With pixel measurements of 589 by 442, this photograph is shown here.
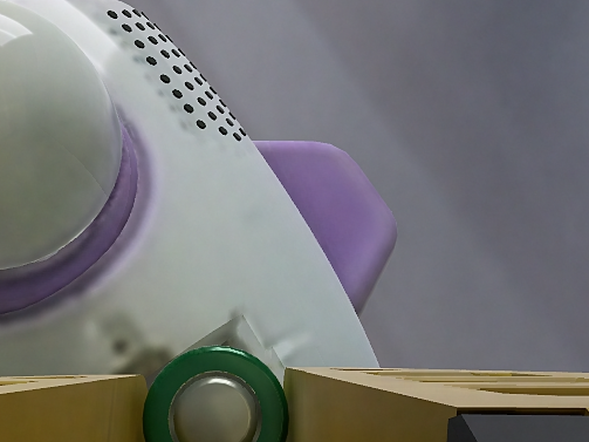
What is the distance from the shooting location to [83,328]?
12.4 cm

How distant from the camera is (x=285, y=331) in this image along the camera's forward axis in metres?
0.132

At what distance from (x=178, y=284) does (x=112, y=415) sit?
6.2 cm

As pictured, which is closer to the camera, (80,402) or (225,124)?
(80,402)

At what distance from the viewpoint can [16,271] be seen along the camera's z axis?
126mm

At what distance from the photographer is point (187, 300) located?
127mm

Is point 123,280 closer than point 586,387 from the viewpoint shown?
No

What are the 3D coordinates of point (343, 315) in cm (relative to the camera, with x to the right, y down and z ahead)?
(0.9, 1.7, 14.6)

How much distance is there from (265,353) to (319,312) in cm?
1.5

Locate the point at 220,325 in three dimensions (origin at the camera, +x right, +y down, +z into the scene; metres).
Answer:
(-0.011, 0.016, 0.127)

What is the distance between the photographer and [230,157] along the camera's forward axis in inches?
5.82

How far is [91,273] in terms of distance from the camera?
0.126 metres

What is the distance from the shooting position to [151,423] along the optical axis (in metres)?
0.074

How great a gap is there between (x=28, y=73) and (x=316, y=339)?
0.203 ft

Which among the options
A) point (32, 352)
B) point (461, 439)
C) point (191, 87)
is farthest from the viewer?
point (191, 87)

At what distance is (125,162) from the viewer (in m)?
0.132

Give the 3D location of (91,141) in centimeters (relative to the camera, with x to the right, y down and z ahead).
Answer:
(-2.8, -1.1, 11.3)

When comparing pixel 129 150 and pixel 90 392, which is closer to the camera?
pixel 90 392

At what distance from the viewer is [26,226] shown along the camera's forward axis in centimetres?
11.0

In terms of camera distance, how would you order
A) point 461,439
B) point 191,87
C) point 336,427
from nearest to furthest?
1. point 461,439
2. point 336,427
3. point 191,87

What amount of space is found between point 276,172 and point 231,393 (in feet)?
0.371

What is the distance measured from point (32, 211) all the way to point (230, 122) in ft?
0.185
